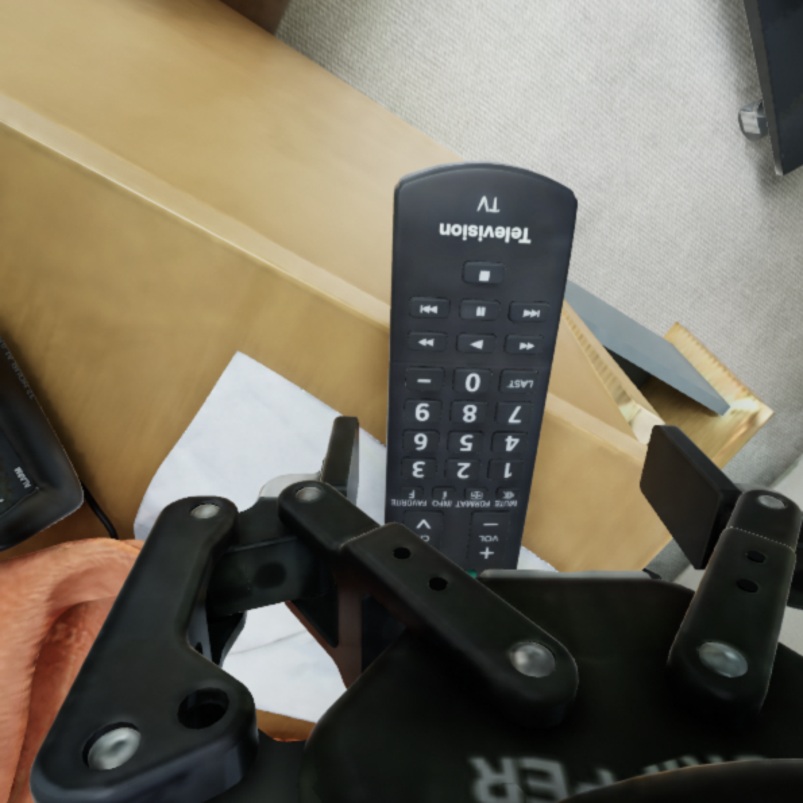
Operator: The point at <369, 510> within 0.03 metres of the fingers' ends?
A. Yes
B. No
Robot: B
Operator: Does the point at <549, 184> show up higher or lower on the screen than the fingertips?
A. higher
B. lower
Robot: A
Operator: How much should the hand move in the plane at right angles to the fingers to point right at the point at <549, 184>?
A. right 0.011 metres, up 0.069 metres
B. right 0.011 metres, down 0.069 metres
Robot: A
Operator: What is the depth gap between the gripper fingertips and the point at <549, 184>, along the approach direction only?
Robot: 0.006 metres
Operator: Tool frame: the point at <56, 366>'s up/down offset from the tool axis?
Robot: Up 0.013 metres
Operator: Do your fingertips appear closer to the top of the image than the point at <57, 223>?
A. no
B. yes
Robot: A
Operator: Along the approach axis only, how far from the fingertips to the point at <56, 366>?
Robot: 0.029 metres
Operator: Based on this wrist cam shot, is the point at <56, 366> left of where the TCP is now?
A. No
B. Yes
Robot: B
